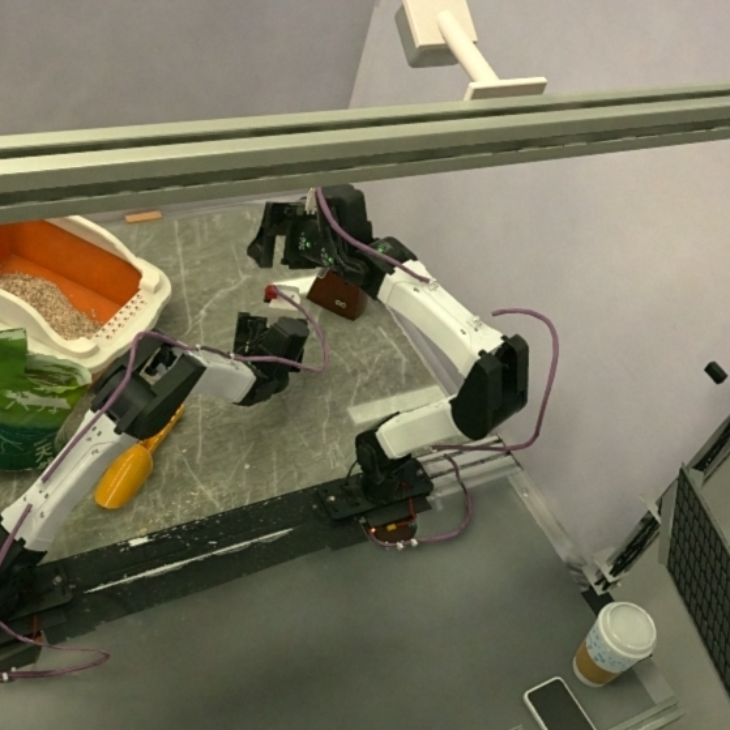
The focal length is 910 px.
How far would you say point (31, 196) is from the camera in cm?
43.1

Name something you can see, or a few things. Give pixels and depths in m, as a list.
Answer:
- paper cup (614, 641): 1.283 m
- phone (554, 698): 1.346 m

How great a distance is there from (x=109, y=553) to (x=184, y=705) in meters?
0.263

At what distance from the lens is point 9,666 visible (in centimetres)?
121.8

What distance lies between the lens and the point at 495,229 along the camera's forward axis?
1.607m

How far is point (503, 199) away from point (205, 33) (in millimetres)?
629

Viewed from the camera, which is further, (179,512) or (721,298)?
(179,512)

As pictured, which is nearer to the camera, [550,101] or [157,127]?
[157,127]

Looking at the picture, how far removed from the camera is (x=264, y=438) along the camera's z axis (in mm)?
1569

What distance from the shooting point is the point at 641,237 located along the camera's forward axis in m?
1.316

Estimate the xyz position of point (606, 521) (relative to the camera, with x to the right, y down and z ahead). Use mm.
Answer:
(401, 260, 1507)

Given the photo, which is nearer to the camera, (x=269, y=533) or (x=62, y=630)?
(x=62, y=630)

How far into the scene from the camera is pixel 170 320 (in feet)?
5.593

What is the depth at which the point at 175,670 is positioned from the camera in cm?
125.2

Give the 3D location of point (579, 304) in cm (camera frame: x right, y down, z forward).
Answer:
(34.3, -9.6, 146.0)

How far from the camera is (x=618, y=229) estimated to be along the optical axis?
1.353 m

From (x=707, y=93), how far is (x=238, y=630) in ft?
3.228

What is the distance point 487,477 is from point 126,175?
1263mm
